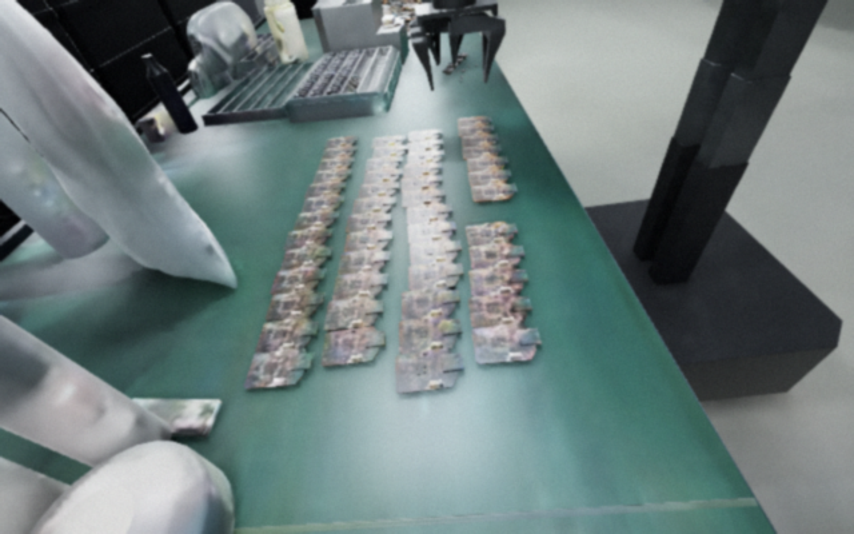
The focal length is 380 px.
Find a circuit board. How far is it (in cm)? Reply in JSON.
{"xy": [367, 188], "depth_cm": 57.6}
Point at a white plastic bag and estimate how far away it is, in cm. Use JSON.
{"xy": [91, 152], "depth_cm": 33.0}
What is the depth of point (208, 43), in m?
0.947
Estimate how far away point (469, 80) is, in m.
0.865
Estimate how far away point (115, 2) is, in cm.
88.5
